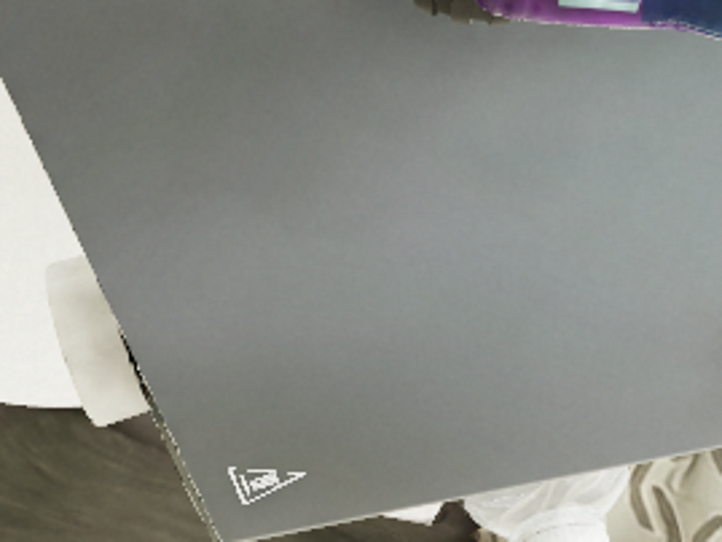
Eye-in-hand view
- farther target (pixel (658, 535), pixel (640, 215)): pixel (658, 535)
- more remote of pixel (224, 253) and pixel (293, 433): pixel (293, 433)
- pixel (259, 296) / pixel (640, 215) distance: 71 millimeters
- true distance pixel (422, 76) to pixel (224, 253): 51 millimeters
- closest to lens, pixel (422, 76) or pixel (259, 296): pixel (422, 76)
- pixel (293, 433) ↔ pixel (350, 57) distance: 109 millimeters
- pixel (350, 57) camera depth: 221 millimeters
